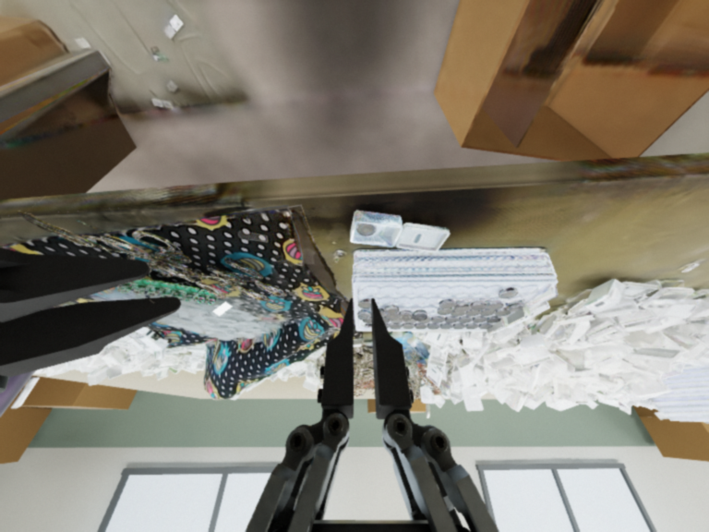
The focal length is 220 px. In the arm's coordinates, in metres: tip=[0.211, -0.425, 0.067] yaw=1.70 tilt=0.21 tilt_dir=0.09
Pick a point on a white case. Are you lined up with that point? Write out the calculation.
White case: at (435, 235)
Spot straight below the gripper: (361, 283)
Offset right in the picture ≈ 0.042 m
Offset up in the picture ≈ 0.028 m
Picture right, in the arm's axes = (cos(yaw), sin(yaw)) = (cos(1.70), sin(1.70)) = (-0.129, 0.992)
Picture up, in the arm's axes = (-sin(yaw), cos(yaw)) = (-0.992, -0.129)
Move = offset right × picture right + offset up × picture up = 0.042 × (-0.129, 0.992) + 0.028 × (-0.992, -0.129) = (-0.033, 0.038) m
Target = tip + move = (0.211, -0.425) + (-0.033, 0.038) = (0.178, -0.387) m
Distance to move = √((-0.033)² + 0.038²) = 0.050 m
Lined up (within 0.02 m)? 0.050 ≥ 0.02, so no
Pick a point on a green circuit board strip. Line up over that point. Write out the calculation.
Green circuit board strip: at (159, 287)
Spot straight below the gripper: (361, 283)
Offset right in the picture ≈ -0.160 m
Offset up in the picture ≈ -0.031 m
Picture right, in the arm's axes = (cos(yaw), sin(yaw)) = (cos(1.70), sin(1.70)) = (-0.129, 0.992)
Picture up, in the arm's axes = (-sin(yaw), cos(yaw)) = (-0.992, -0.129)
Move = offset right × picture right + offset up × picture up = -0.160 × (-0.129, 0.992) + (-0.031) × (-0.992, -0.129) = (0.051, -0.155) m
Target = tip + move = (0.211, -0.425) + (0.051, -0.155) = (0.262, -0.580) m
Distance to move = √(0.051² + (-0.155)²) = 0.163 m
Lined up before moving (within 0.02 m)? 0.163 ≥ 0.02, so no
